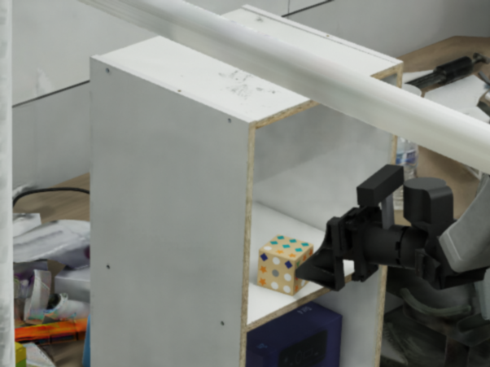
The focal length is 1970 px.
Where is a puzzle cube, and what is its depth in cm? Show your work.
Position in the image: (273, 260)
Endpoints: (276, 291), (291, 237)
Span in the image = sqrt((291 - 276)**2 + (291 - 237)**2) = 56 px
True span ~ 8.0 cm
Distance = focal length * true span / span in the image = 1970 * 8.0 / 56 = 281.4 cm
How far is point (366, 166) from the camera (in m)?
2.799
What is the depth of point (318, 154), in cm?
285.5
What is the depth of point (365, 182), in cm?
260.2
